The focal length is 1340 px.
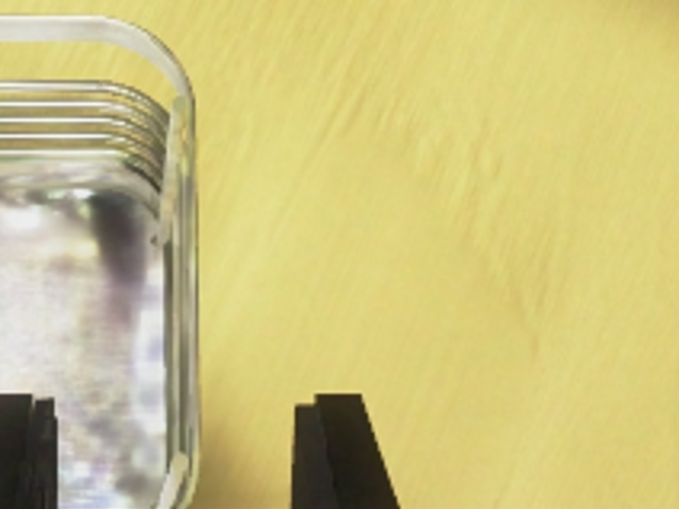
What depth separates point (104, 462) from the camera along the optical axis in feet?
1.042

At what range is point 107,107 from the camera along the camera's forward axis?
0.288m

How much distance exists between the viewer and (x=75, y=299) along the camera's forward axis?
327 millimetres

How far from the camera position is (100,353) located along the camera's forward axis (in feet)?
1.064
